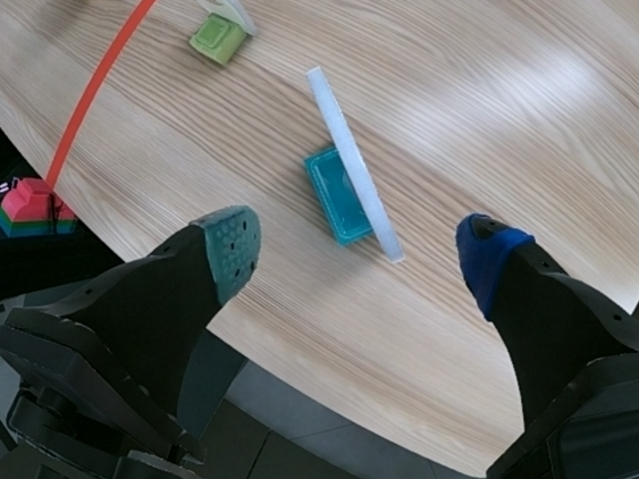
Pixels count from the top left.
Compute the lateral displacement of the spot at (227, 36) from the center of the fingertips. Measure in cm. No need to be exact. 11 left
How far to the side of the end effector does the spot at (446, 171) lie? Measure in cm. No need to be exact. 5 right
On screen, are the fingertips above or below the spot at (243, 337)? Above.
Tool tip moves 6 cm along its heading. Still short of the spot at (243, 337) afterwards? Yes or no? No.
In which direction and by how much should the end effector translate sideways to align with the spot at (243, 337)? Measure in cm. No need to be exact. 10 left
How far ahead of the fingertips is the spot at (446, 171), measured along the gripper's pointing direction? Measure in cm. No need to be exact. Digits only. 12
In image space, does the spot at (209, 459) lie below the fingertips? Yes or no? Yes.
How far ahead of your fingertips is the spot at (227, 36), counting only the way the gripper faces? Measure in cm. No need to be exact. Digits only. 16
